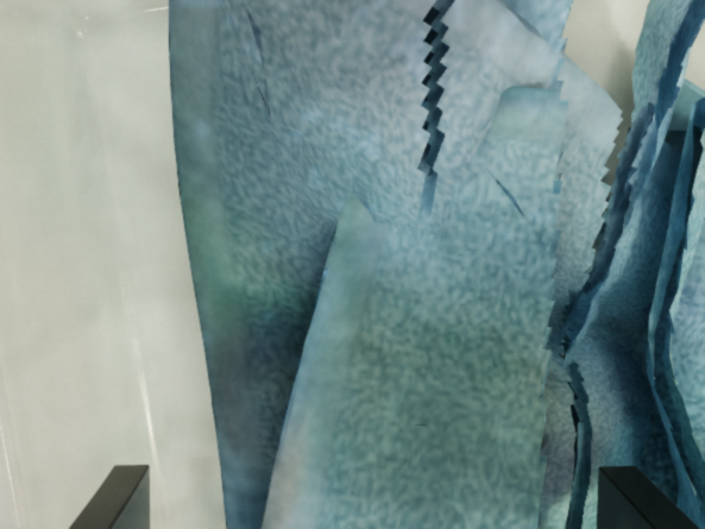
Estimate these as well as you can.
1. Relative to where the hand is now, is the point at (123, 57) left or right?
Left
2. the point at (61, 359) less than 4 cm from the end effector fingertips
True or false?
False
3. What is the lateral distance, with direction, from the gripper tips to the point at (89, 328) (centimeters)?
7.3 cm left
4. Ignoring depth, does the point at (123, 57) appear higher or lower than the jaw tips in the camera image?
Higher
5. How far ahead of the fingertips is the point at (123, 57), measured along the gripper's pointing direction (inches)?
Roughly 2.1 in
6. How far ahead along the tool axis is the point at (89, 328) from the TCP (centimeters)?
Roughly 4.5 cm
